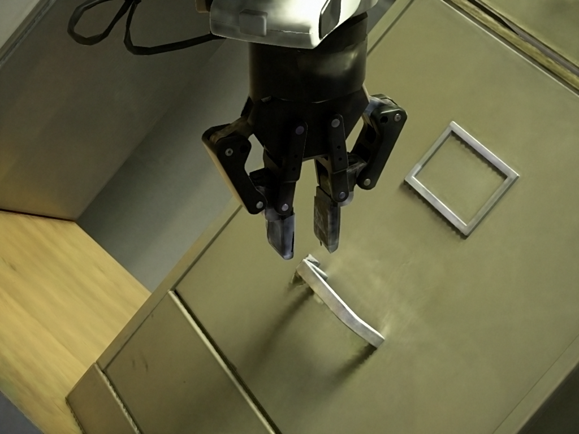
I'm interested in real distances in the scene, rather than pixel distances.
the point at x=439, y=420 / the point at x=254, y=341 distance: 7.8 inches.
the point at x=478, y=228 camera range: 41.4 inches.
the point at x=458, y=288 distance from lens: 40.9 inches.
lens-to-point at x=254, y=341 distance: 45.3 inches.
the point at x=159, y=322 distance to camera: 48.6 inches.
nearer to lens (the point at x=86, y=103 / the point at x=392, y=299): The point at x=392, y=299.
